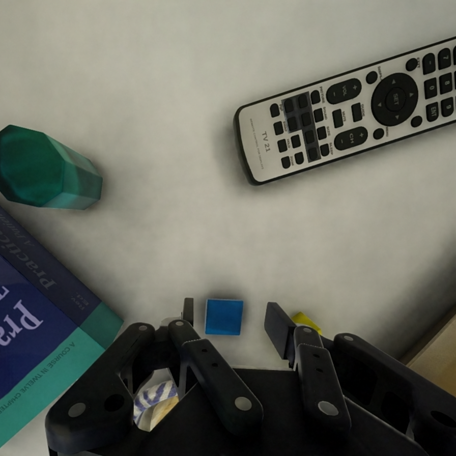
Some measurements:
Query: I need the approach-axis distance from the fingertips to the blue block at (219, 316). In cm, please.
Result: roughly 0.5 cm
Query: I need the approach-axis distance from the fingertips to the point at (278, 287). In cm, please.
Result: roughly 2.1 cm
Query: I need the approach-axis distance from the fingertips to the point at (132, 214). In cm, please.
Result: roughly 2.1 cm
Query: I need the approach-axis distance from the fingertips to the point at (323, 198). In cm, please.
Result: roughly 2.3 cm
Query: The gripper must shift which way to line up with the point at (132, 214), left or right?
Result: left
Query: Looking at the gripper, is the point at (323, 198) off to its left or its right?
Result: right
